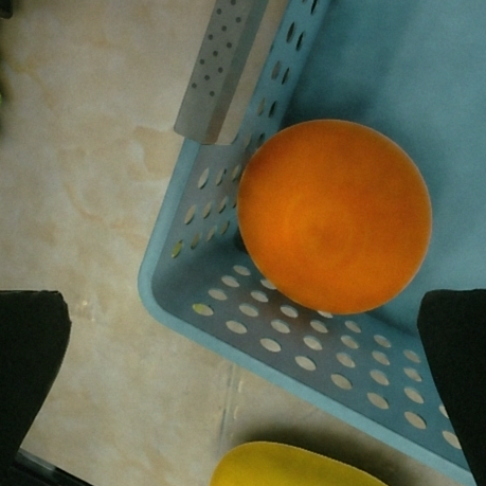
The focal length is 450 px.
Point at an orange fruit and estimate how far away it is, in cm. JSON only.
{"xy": [317, 225], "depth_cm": 16.8}
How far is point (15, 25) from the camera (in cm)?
25.4
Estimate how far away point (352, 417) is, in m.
0.158
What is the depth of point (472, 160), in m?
0.204
